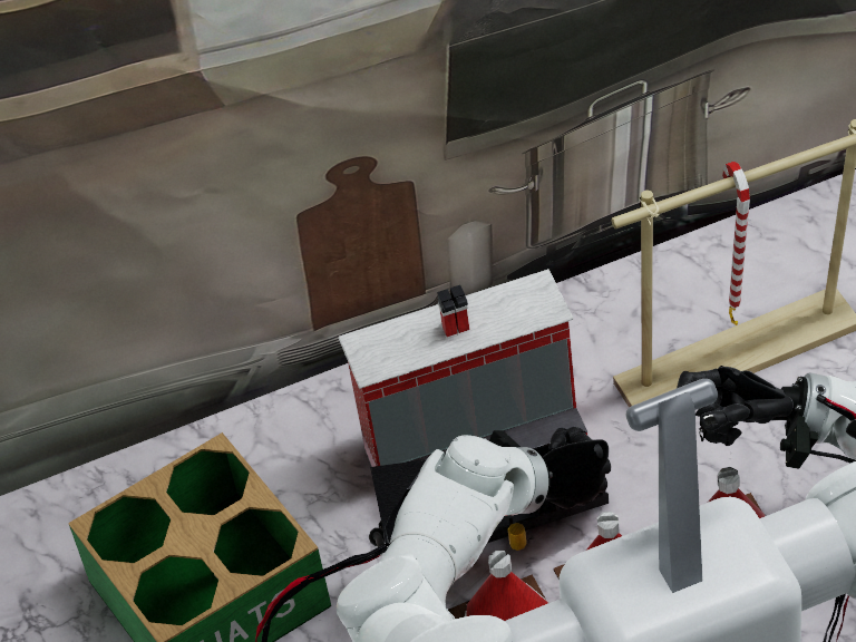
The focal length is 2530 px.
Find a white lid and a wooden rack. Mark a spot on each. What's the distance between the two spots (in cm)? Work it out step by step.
White lid: at (503, 308), depth: about 312.3 cm
Wooden rack: at (751, 352), depth: about 331.4 cm
Gap in the image plane: about 33.7 cm
Depth gap = 331.4 - 312.3 = 19.1 cm
Straight-line distance = sqrt(gap in the image plane^2 + depth gap^2) = sqrt(33.7^2 + 19.1^2) = 38.7 cm
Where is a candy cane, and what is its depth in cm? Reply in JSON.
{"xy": [740, 212], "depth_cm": 305.9}
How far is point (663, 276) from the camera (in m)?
3.435
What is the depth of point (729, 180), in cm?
304.1
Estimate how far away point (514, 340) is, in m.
3.104
